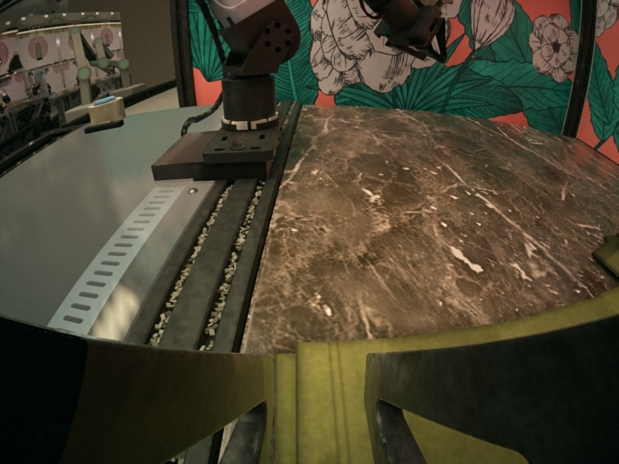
Q1. How far off is the spot at pixel (340, 426) from whoever took this picture (m)? Just the number.
A1. 0.099

Q2. How far back from the lens is the spot at pixel (497, 49) (m)? Just the number.
A2. 0.514

Q3. Give the depth of the spot at pixel (274, 130) relative to the camera. Answer in m. Just the number.
A3. 0.329

Q4. I want the depth gap: how far behind the spot at pixel (193, 393) is the black rectangular bar seen at (87, 130) (m)? Just the number.
A4. 0.472

